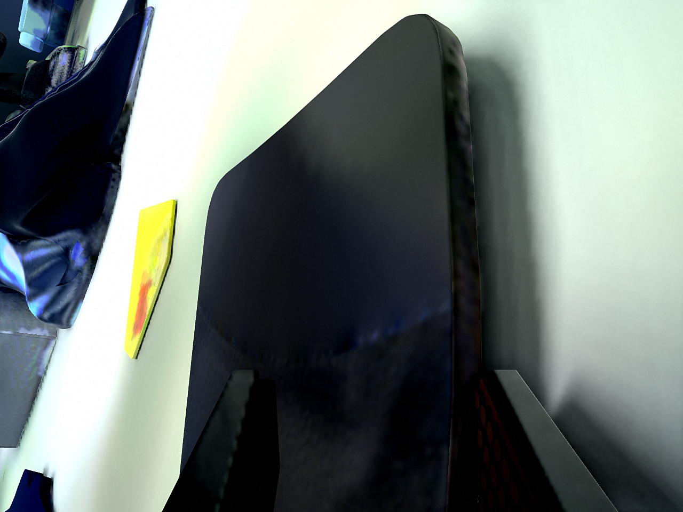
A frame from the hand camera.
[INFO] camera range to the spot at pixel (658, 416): 8.1 cm
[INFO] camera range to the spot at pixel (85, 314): 43.4 cm
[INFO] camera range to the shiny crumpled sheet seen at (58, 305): 46.0 cm
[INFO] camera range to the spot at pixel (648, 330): 8.5 cm
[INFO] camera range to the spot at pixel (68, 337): 47.4 cm
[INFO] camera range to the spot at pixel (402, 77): 11.9 cm
